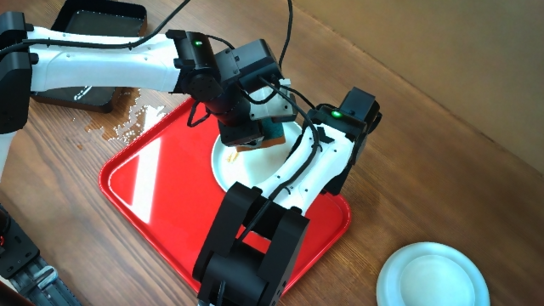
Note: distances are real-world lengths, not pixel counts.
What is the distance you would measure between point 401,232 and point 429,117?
0.254m

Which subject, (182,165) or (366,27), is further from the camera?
(366,27)

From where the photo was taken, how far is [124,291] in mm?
923

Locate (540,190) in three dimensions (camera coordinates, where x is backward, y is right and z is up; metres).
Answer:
(-1.005, 0.492, -0.069)

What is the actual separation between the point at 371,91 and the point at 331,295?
428 mm

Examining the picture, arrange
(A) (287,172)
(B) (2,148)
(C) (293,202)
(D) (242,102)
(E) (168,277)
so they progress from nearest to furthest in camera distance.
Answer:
(C) (293,202), (A) (287,172), (B) (2,148), (D) (242,102), (E) (168,277)

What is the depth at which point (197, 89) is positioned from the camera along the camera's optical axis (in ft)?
2.443

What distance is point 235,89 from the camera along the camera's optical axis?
2.662ft

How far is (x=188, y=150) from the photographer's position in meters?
1.050

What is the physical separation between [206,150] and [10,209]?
1.219 feet

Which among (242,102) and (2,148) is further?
(242,102)

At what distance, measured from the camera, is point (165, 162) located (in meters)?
1.038

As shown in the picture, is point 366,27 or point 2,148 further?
point 366,27

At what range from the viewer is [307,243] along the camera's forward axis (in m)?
0.958

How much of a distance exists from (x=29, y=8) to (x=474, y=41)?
95.3 cm

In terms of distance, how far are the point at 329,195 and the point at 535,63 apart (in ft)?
1.329

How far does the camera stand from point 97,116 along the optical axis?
3.589 ft

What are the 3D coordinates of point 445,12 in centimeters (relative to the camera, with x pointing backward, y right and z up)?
(-93.6, 29.7, 24.1)

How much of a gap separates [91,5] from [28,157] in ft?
1.226

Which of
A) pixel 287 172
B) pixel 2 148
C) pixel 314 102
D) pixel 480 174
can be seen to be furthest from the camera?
pixel 314 102

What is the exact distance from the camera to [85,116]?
109.4 cm

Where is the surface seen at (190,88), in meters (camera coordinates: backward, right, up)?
(-0.739, -0.110, 0.087)

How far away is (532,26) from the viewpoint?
0.830 meters
